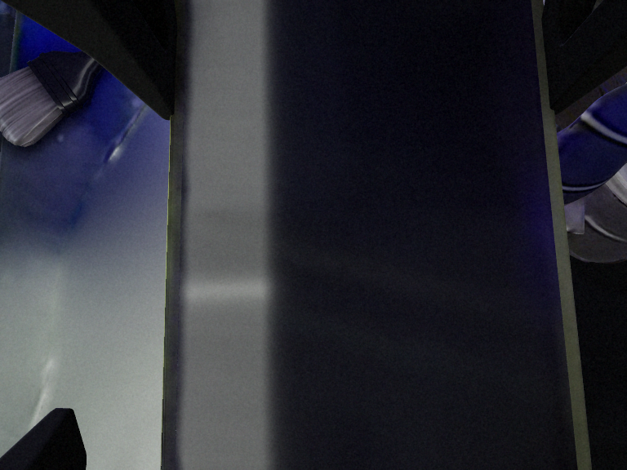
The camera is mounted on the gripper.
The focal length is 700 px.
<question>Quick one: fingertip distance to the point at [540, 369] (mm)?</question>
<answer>Approximately 36 millimeters.</answer>
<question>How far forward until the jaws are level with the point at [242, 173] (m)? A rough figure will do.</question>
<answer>Something like 0.04 meters.</answer>
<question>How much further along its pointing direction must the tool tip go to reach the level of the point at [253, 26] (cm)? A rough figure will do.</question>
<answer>7 centimeters along the approach axis.</answer>
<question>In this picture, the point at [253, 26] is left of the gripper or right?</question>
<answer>The answer is left.</answer>
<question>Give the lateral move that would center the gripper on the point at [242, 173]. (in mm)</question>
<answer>It comes to 24 millimeters to the left.</answer>
